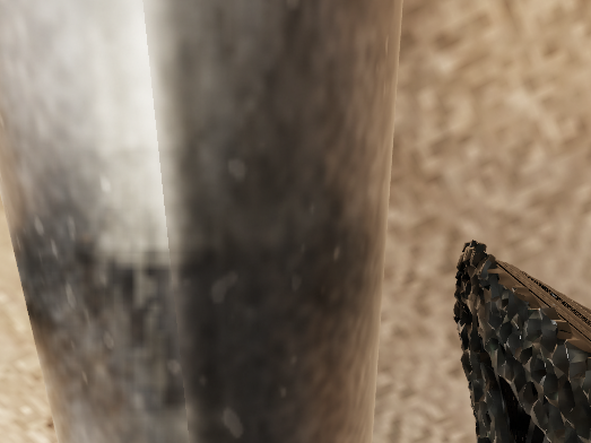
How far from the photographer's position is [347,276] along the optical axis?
9.6cm

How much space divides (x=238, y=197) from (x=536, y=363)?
0.040 metres

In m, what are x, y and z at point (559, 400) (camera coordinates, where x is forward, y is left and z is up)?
(0.076, -0.028, -0.019)

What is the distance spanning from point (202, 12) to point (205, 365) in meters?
0.044

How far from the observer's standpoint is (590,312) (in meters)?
0.084

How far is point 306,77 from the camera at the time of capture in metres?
0.077

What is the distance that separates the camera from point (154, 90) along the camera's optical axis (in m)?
0.073

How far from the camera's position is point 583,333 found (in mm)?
77

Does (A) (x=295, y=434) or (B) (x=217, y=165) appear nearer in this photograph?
(B) (x=217, y=165)

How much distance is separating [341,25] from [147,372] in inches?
1.95

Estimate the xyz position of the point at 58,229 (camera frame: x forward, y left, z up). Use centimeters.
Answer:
(8.6, 2.8, -0.1)

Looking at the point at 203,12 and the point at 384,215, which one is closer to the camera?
the point at 203,12

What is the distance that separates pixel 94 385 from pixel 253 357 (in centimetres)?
2.3

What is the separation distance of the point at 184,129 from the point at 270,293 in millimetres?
24

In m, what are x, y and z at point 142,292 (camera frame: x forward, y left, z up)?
(0.086, 0.018, -0.008)

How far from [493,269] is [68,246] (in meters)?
0.058

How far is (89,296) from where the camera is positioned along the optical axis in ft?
0.291

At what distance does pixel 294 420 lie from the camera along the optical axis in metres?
0.101

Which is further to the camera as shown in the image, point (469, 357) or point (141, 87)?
point (469, 357)

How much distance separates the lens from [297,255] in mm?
88

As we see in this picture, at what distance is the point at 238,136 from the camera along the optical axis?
0.077 meters
